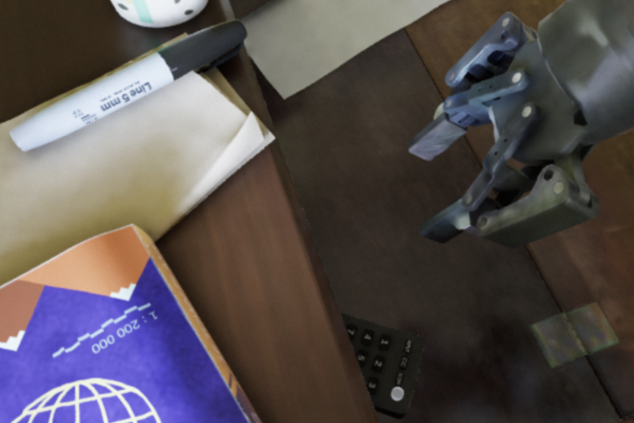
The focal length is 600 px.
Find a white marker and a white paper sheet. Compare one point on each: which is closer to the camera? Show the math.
White marker: pixel (77, 117), depth ≈ 31.2 cm
White paper sheet: pixel (319, 21), depth ≈ 74.9 cm
Compare the depths: 31.2 < 74.9
Closer to the camera: white marker
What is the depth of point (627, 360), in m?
0.542
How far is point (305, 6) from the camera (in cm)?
76.2
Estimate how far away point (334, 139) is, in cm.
65.2
